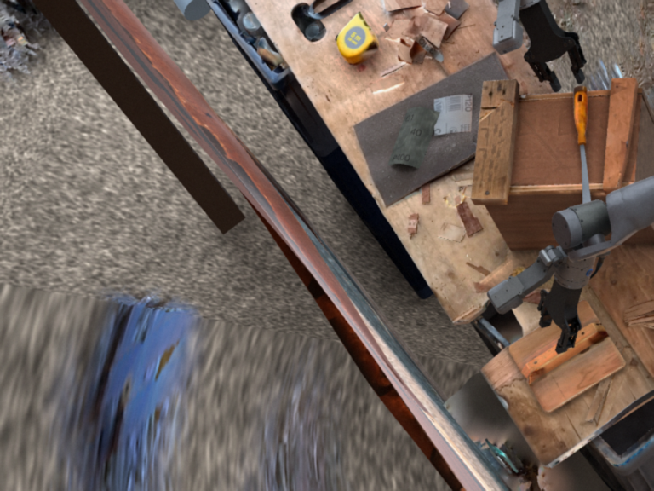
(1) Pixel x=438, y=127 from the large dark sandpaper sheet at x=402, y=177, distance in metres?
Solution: 0.11 m
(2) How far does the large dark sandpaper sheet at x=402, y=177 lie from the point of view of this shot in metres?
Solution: 4.39 m
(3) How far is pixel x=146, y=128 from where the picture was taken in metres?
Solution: 5.23 m
